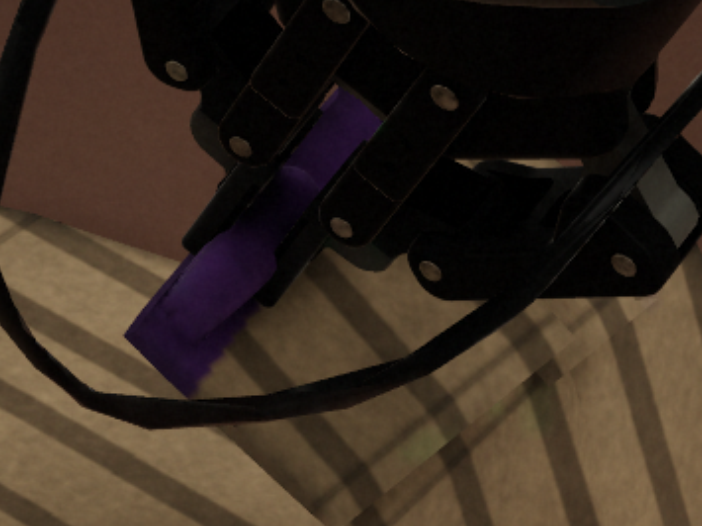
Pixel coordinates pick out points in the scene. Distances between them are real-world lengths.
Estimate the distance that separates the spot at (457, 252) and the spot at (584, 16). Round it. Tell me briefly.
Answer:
I'd say 0.10 m.
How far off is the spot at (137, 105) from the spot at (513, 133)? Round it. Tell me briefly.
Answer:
I'd say 0.36 m.
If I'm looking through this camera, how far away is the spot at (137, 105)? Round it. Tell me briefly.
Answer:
I'd say 1.45 m.
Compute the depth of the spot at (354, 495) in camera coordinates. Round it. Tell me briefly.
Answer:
Looks like 1.17 m.
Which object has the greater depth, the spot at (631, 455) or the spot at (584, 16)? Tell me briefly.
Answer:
The spot at (631, 455) is more distant.
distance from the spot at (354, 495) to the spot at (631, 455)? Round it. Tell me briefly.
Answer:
It's about 0.09 m.
